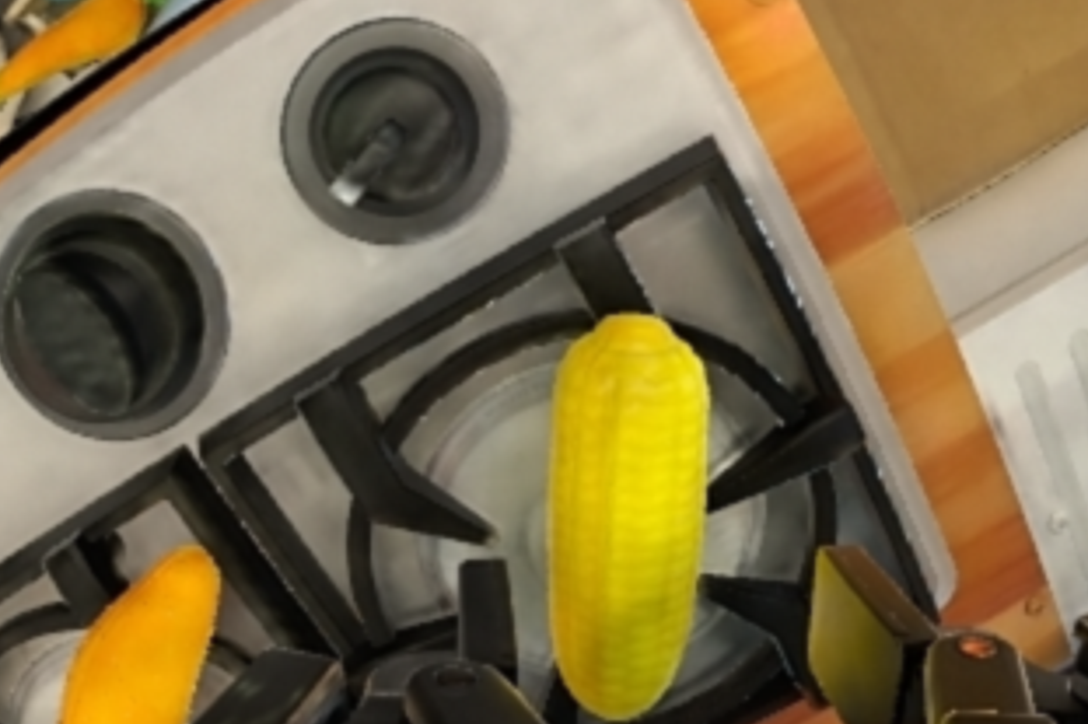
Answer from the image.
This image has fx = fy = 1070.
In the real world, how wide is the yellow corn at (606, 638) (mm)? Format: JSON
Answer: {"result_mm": 31}
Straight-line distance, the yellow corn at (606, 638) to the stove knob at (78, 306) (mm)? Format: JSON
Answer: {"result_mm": 130}
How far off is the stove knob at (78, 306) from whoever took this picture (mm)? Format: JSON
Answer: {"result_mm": 211}
